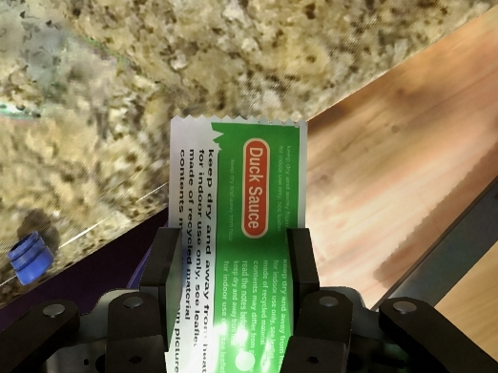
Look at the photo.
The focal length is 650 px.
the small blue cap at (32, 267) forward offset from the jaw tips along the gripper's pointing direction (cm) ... 16.4
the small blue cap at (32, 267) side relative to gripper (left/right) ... left
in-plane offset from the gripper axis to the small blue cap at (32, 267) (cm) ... 12.8 left / 10.0 down
